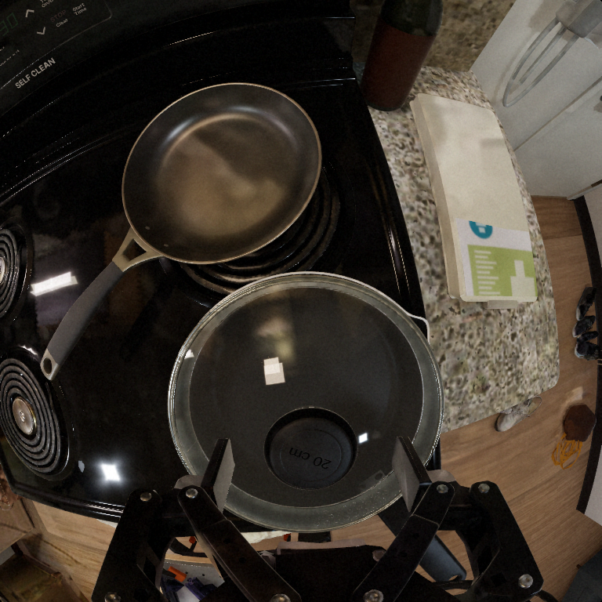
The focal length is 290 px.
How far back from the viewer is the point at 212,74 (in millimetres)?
296

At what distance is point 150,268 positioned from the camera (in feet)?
1.01

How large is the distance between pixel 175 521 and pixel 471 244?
1.180 ft

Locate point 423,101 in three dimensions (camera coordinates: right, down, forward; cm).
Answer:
(16.5, -26.8, 30.6)

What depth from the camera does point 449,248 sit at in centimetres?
31.2

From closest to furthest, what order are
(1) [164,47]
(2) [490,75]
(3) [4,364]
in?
(1) [164,47] → (3) [4,364] → (2) [490,75]

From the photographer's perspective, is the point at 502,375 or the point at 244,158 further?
the point at 502,375

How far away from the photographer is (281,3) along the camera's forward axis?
22.3cm

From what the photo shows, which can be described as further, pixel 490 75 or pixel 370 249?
pixel 490 75

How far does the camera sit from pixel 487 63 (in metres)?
0.39

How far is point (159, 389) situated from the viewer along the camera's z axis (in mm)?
299

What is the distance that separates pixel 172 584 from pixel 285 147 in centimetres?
82.9

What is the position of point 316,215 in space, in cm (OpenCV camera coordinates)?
(1.6, -8.9, 29.5)

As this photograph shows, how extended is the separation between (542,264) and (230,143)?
0.49 m

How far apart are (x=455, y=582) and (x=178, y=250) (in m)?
0.37

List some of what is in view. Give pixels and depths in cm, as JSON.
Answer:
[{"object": "dark bottle", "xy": [421, 19], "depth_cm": 19.5}, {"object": "stove burner coil", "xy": [306, 229], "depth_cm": 29.4}, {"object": "cream rectangular package", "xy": [475, 223], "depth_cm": 29.8}, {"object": "frying pan", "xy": [177, 187], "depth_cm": 29.3}]

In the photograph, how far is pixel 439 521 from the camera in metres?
0.08

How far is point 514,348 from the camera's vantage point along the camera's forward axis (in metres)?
0.35
